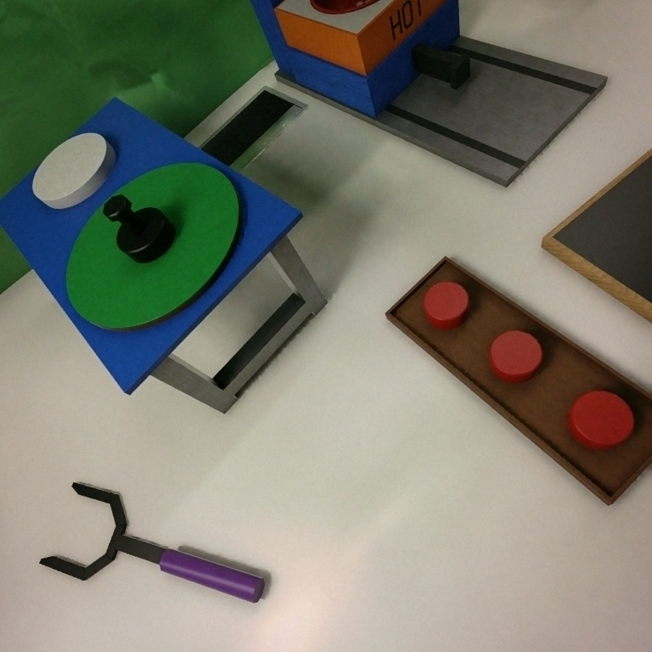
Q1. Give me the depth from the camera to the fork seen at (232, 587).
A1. around 0.323 m

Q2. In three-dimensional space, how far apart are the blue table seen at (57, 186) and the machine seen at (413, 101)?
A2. around 0.377 m

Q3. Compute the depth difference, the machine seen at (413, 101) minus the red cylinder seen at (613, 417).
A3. around 0.206 m

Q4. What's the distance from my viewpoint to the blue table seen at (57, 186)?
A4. around 0.412 m

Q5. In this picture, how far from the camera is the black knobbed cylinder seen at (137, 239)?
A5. around 0.327 m

